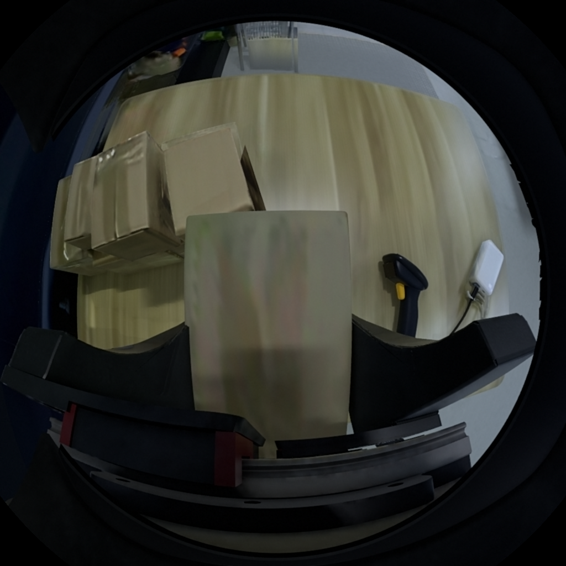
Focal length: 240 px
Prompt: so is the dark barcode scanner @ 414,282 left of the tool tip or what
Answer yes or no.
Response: no

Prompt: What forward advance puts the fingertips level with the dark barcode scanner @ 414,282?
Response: 14.1 centimeters forward.

